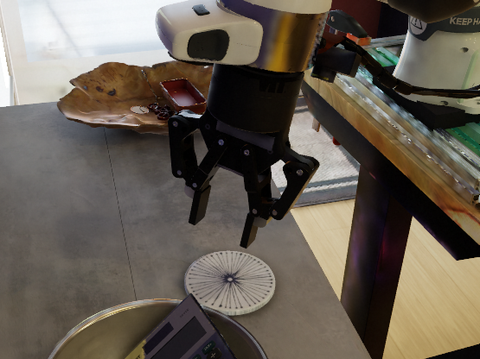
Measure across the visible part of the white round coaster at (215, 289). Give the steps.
Physical size ≈ 10.3 cm
Opposite edges: (184, 283), (275, 283)
Apparent size = 275 − 184 = 91 px
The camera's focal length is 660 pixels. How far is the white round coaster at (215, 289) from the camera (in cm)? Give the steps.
Depth = focal length × physical size ÷ apparent size = 660 × 10.3 ÷ 91 = 74.7 cm
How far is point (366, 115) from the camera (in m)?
1.045
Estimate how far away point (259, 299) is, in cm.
72.6
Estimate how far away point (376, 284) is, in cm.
114.6
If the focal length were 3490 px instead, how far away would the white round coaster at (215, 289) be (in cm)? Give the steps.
Depth = focal length × physical size ÷ apparent size = 3490 × 10.3 ÷ 91 = 395.0 cm
